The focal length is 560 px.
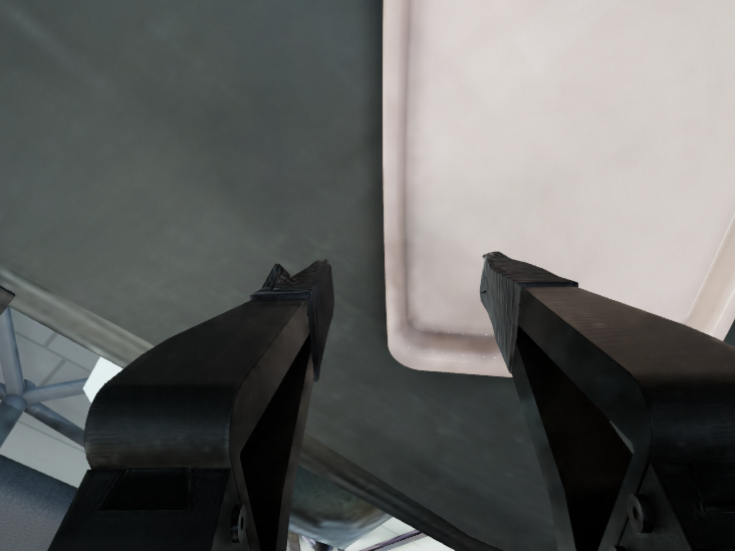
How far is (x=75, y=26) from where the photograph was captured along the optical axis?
0.615 ft

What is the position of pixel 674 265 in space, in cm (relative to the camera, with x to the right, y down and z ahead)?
(13.0, -0.4, 23.9)

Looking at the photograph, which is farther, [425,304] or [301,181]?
[425,304]

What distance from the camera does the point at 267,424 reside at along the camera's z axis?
114 mm

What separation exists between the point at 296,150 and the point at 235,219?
0.041 metres

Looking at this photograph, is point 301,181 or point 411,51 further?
point 301,181

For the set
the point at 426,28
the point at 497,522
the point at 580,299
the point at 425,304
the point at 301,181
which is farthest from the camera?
the point at 497,522

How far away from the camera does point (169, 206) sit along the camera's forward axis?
0.748ft

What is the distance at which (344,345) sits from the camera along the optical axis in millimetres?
273

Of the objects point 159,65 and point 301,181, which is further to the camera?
point 301,181

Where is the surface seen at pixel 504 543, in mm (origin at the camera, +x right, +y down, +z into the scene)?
(93, 182, 382)

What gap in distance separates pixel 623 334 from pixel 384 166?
5.07 inches

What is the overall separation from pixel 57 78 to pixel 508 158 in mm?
164

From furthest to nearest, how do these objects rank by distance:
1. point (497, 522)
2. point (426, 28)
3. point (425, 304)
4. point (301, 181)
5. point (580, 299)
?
point (497, 522) → point (425, 304) → point (301, 181) → point (426, 28) → point (580, 299)

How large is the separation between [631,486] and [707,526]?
0.013 metres

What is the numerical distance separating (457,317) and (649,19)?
13.7 centimetres

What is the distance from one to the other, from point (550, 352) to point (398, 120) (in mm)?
116

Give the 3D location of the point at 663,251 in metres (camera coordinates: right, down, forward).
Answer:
(0.123, -0.010, 0.235)

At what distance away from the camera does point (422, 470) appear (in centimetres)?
33.3

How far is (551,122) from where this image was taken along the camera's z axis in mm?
202

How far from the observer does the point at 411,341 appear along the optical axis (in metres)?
0.258

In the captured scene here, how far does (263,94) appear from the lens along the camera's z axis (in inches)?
7.89

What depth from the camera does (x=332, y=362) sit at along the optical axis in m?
0.280
